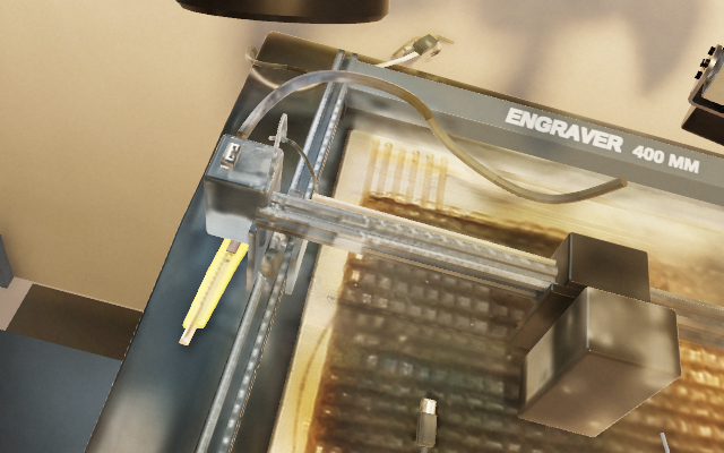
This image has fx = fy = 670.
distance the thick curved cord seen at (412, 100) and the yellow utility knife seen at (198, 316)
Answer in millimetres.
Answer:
232
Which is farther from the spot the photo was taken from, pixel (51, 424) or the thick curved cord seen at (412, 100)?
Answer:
pixel (51, 424)
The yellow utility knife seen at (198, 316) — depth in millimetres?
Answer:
520
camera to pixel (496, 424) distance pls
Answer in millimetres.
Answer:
511
